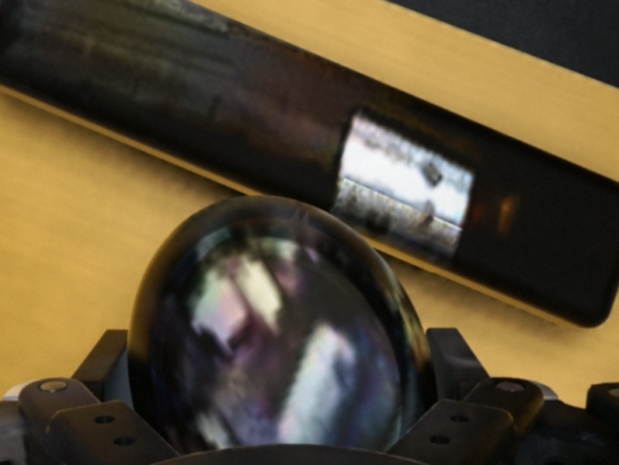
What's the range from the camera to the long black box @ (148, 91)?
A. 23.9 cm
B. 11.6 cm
A
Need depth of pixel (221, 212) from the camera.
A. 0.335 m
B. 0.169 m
B
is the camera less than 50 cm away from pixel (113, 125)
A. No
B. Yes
B
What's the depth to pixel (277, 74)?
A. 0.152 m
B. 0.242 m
B
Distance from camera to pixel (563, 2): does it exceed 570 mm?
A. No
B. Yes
B
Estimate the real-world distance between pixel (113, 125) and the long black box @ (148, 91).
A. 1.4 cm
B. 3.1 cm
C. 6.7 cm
A
